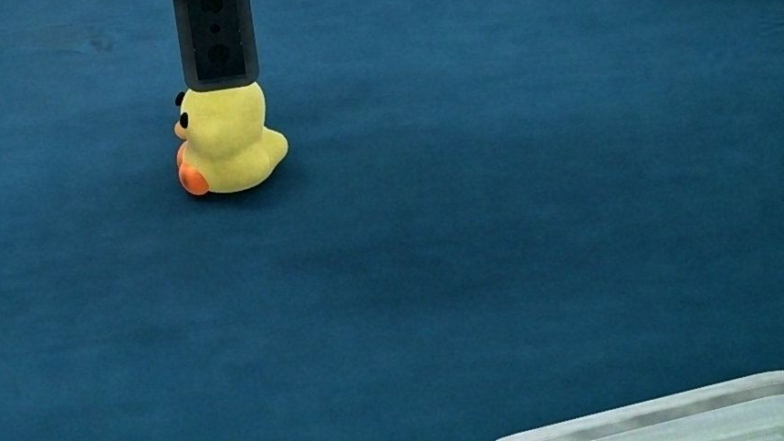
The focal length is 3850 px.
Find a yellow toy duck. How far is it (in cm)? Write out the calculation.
Position in the image: (213, 152)
Opposite edges: (183, 144), (279, 133)
Apparent size = sqrt((279 - 183)^2 + (144 - 133)^2) = 97 px
Actual size: about 3.0 cm
Depth = focal length * actual size / apparent size = 3850 * 3.0 / 97 = 119.1 cm
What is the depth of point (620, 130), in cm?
118.8
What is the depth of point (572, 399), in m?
1.050
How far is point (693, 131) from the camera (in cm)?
118.2
